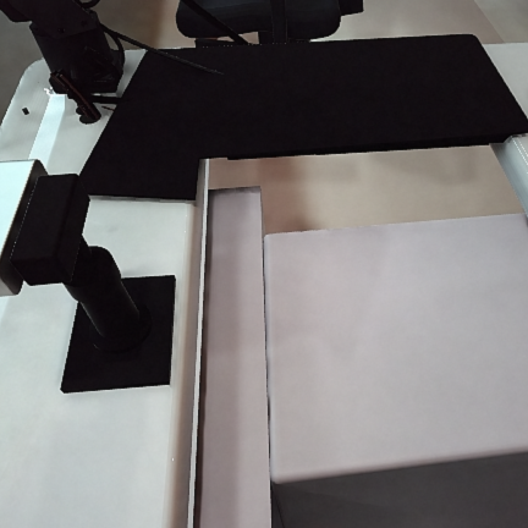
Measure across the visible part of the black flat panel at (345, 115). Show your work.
Actual span ≈ 39.1 cm
Edge pixels: (104, 128), (520, 106)
Span in the image = √((520 - 104)² + (128 - 106)²) = 417 px
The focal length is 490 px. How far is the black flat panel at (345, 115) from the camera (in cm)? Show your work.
Depth = focal length × actual span / span in the image = 490 × 39.1 / 417 = 45.9 cm
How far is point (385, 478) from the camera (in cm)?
32.5
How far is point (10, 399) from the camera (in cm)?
28.5
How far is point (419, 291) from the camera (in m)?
0.391
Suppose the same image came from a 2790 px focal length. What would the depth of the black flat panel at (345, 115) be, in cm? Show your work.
Depth = focal length × actual span / span in the image = 2790 × 39.1 / 417 = 261.6 cm
